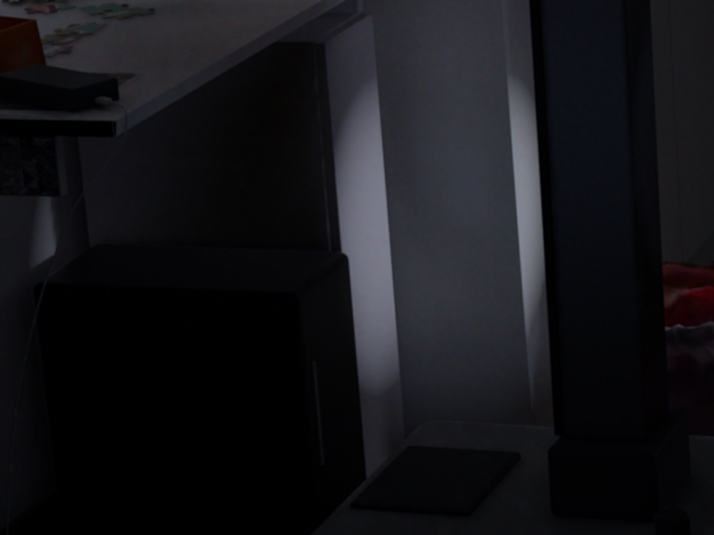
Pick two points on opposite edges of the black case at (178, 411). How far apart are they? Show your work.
Real size ≈ 41.0 cm
Opposite edges: (46, 407), (361, 418)
Size in pixels = √((361 - 46)² + (418 - 407)²) = 315 px
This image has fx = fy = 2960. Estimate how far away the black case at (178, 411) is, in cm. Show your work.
Distance from the camera = focal length · real size / size in pixels = 2960 · 41.0 / 315 = 385.3 cm
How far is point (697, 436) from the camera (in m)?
3.642
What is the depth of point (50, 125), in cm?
311.4
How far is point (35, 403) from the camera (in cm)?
392.2
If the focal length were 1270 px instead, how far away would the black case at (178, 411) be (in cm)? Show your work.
Distance from the camera = focal length · real size / size in pixels = 1270 · 41.0 / 315 = 165.3 cm
